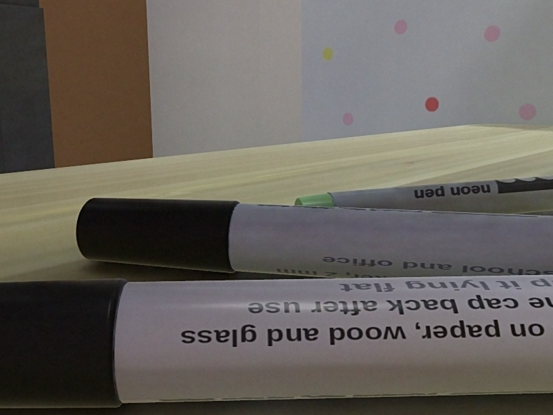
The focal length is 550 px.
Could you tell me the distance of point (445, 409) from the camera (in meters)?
0.08

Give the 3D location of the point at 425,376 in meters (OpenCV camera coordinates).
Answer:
(0.019, 0.022, 0.072)

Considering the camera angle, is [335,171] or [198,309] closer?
[198,309]

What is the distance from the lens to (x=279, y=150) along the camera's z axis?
1.344 ft

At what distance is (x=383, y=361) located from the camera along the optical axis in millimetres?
71

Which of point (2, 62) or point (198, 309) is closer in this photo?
point (198, 309)

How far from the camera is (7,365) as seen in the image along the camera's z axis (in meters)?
0.07

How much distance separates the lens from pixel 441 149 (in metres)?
0.41

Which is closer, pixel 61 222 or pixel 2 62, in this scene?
pixel 61 222

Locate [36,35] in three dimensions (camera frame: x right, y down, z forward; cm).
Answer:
(-21.4, -15.4, 47.9)

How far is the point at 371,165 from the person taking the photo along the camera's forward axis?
0.32 metres

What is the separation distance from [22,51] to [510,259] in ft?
1.56

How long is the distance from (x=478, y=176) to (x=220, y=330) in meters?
0.24

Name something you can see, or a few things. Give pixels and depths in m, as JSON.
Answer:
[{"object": "white marker", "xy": [432, 326], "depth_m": 0.072}]

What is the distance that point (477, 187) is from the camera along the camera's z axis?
178mm

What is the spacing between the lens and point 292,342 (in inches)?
2.75

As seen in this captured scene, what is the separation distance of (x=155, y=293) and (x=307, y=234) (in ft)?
0.17
